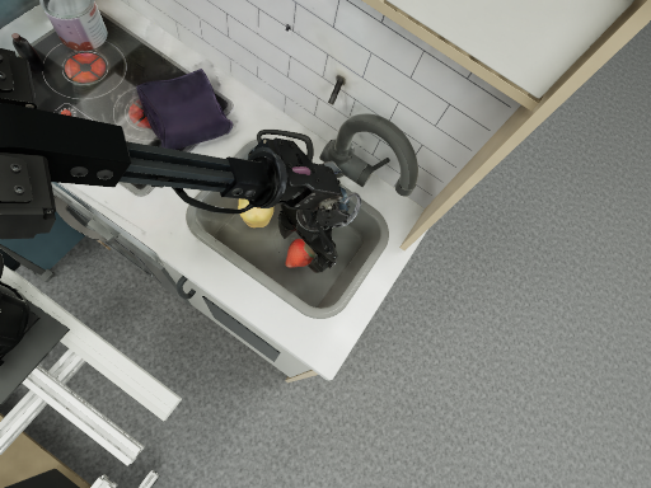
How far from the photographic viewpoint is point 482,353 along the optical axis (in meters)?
1.181

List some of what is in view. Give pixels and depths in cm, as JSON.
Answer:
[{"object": "dark bottle", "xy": [24, 48], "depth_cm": 51.4}, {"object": "purple cloth", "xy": [191, 107], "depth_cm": 55.8}]

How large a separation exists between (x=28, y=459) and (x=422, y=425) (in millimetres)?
914

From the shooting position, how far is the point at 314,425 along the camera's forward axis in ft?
3.426

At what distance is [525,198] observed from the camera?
1393 mm

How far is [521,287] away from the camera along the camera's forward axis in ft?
4.182

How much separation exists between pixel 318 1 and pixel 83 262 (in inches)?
38.47

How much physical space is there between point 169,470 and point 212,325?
1.140 feet

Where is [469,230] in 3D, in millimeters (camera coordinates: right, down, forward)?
(467, -43, 1314)

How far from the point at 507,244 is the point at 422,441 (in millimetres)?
666

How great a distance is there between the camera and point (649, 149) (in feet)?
5.139

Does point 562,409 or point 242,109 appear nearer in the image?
point 242,109

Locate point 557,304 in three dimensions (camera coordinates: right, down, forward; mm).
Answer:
(728, 189, 1275)

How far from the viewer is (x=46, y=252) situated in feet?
3.309

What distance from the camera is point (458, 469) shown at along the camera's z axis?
1064 mm

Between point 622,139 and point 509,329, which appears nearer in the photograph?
point 509,329

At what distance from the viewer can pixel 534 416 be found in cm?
114.4

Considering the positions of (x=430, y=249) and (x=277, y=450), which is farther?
(x=430, y=249)
